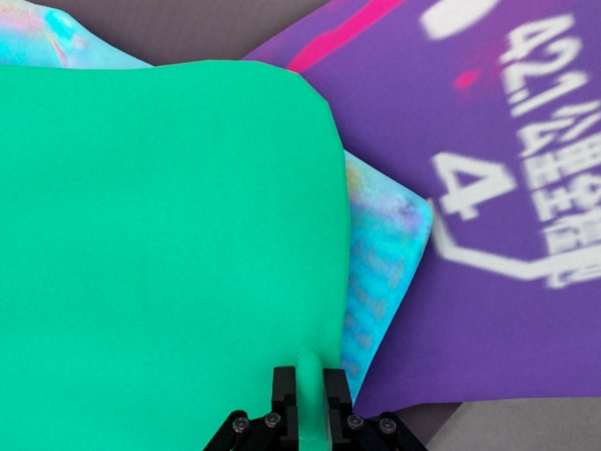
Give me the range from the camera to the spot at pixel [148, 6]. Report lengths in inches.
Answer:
I'd say 10.2 in.
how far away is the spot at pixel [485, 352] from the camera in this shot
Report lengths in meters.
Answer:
Close to 0.184 m.
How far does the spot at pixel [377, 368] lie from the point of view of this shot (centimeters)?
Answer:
I'd say 20.5 cm.
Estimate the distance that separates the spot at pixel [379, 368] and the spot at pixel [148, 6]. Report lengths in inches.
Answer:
9.1 in
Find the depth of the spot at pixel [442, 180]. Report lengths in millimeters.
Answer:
The depth is 185 mm.
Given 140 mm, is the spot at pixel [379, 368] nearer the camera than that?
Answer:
no
